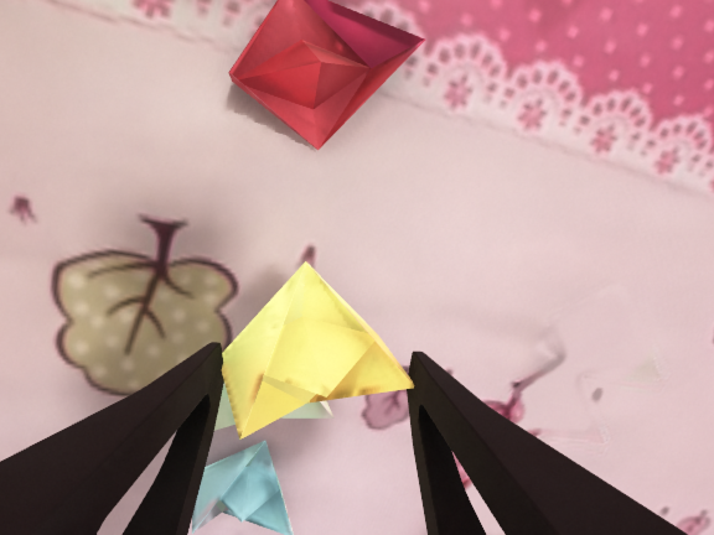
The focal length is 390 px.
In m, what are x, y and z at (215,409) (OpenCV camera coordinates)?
(-0.040, 0.040, 0.104)

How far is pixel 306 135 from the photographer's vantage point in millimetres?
144

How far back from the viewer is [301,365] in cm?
10.9

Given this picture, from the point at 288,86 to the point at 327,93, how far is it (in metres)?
0.016

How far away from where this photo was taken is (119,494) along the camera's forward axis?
0.057 m

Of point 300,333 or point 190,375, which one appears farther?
point 300,333

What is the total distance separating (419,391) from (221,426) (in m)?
0.111

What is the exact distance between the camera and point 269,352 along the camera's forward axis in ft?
0.326

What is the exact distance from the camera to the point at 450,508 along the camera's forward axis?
91 millimetres

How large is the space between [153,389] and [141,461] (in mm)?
15

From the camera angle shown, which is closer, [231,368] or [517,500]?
[517,500]

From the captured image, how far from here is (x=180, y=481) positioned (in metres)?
0.087

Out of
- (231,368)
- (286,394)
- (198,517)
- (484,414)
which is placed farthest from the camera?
(198,517)

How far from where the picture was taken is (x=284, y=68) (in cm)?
12.4

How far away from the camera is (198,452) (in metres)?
0.092

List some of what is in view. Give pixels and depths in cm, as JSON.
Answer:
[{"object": "light blue paper boat", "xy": [246, 488], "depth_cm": 19.7}, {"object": "yellow paper boat", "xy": [294, 334], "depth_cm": 11.5}, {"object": "red paper boat", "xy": [296, 61], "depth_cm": 12.5}]

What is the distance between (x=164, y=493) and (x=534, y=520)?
77 millimetres

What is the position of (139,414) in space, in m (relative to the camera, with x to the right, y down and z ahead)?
(-0.039, 0.026, 0.065)
